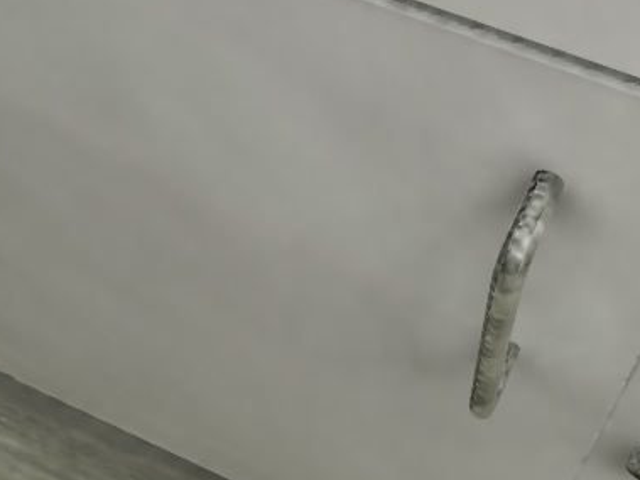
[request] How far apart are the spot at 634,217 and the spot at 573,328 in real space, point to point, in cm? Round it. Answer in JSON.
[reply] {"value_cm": 7}
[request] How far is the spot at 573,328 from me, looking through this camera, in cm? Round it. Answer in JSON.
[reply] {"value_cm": 30}
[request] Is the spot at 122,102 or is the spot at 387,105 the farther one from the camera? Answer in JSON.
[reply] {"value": "spot at 122,102"}
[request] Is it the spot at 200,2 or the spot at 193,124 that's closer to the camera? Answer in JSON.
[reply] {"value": "spot at 200,2"}
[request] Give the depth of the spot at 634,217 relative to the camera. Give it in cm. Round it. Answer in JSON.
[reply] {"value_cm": 24}
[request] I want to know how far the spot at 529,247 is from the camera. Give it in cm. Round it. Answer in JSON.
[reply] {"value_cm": 23}
